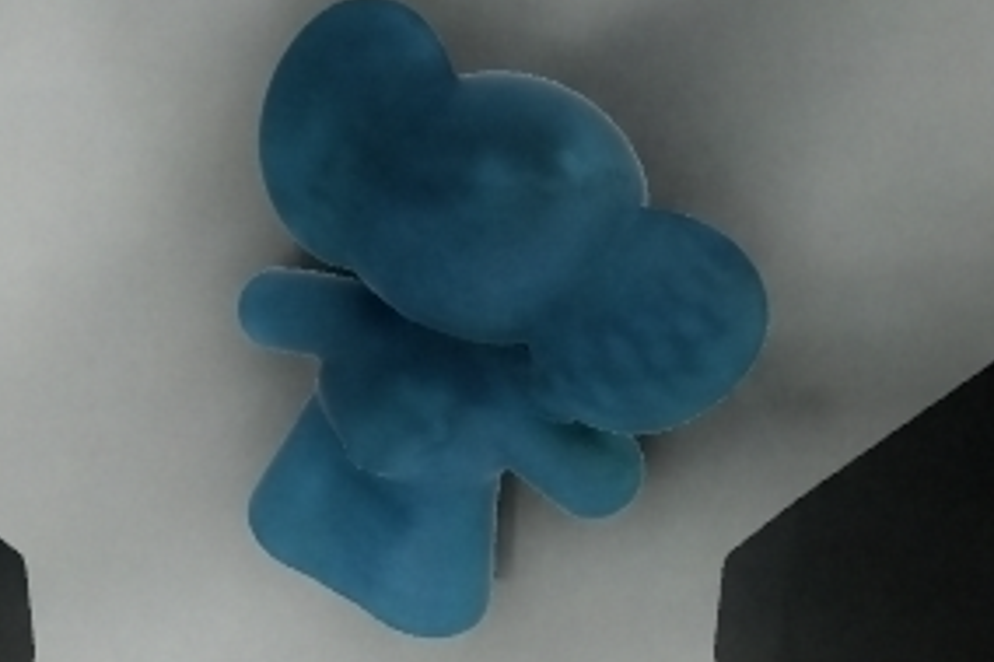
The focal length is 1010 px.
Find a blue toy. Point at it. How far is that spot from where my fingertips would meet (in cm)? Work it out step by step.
Where the fingertips would meet: at (373, 603), depth ~ 9.7 cm
Blue toy: at (446, 285), depth ~ 13.8 cm
Ahead = object depth - fingertip depth = 13.8 - 9.7 = 4.1 cm
Right of the fingertips ~ 1.0 cm
Down from the fingertips ~ -3.3 cm
Distance = sqrt(ahead**2 + right**2 + down**2) = sqrt(4.1**2 + 1.0**2 + (-3.3)**2) = 5.4 cm
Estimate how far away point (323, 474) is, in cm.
16.2
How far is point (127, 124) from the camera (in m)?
0.196
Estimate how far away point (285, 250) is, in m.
0.188
